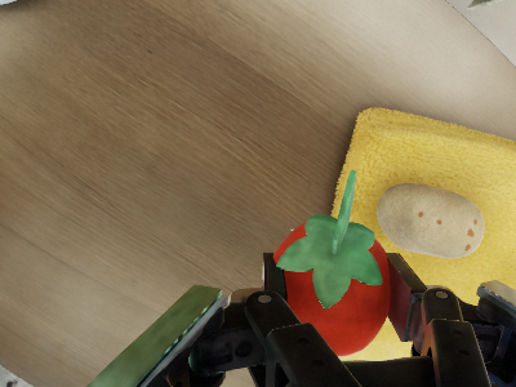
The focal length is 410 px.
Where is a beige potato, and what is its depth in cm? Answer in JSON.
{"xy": [446, 213], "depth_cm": 20.3}
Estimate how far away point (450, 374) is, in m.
0.081
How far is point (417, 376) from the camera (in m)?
0.090
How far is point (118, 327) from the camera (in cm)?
29.6
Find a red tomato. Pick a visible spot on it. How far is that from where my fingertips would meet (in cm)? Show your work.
Where the fingertips would meet: at (329, 271), depth ≈ 17.3 cm
Red tomato: at (319, 292), depth ≈ 14.1 cm
Forward = object depth − fingertip depth = 14.1 − 17.3 = -3.2 cm
Right of the fingertips ≈ -0.8 cm
Down from the fingertips ≈ 0.3 cm
Total distance = √(forward² + right² + down²) = √((-3.2)² + (-0.8)² + 0.3²) = 3.3 cm
